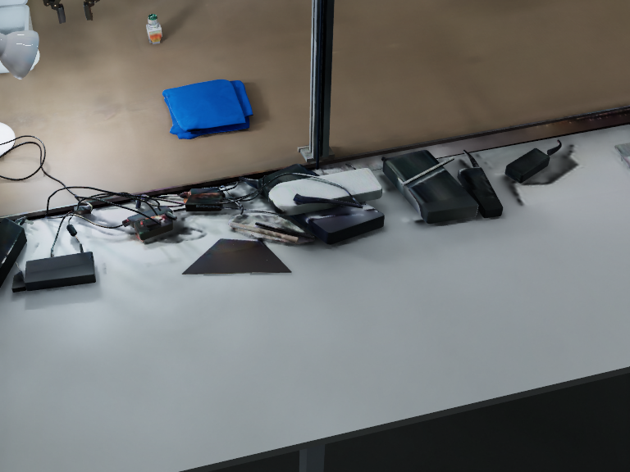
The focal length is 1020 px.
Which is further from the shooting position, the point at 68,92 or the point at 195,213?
the point at 68,92

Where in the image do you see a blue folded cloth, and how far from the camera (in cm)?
(224,95), 263.1 cm

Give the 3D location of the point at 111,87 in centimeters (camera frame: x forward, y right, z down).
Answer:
(268.5, -53.5, -39.2)

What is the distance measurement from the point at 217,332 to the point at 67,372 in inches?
12.55

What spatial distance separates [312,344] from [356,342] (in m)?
0.09

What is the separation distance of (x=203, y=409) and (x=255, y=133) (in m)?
0.81

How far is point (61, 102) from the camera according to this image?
2.64 metres

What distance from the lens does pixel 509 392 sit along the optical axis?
207.8cm

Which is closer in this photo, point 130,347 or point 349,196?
point 130,347

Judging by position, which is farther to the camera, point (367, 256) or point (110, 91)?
point (110, 91)

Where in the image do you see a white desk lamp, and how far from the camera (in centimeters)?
(22, 60), 227.3 centimeters

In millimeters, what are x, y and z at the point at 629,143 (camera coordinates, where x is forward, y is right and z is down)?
(2593, 800, -235)

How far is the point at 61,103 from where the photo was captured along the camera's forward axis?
103.73 inches

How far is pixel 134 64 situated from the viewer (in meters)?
2.75

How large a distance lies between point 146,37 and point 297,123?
55.2 centimetres

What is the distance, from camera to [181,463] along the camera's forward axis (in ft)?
6.40

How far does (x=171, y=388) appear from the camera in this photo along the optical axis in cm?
206.5

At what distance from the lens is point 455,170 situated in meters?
2.52

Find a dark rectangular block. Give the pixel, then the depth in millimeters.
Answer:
(337, 218), 2339 millimeters

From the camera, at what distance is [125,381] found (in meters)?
2.08

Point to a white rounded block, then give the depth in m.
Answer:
(327, 188), 2.355 m
